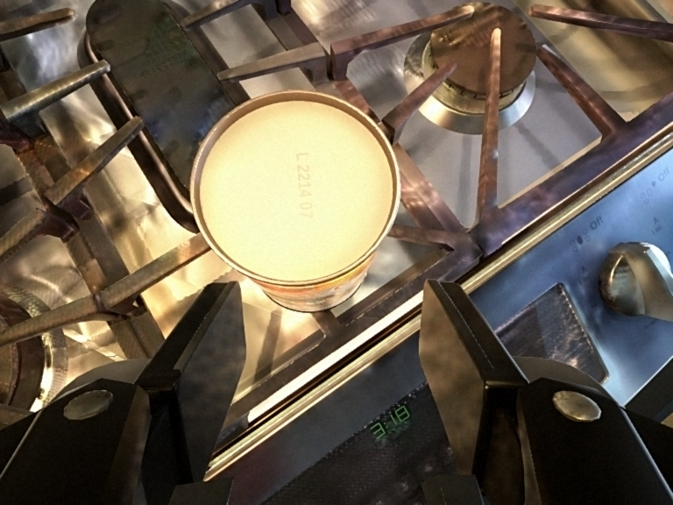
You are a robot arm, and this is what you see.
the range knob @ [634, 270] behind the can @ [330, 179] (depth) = 113 mm
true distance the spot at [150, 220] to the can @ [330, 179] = 236 mm
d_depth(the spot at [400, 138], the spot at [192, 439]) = 289 mm
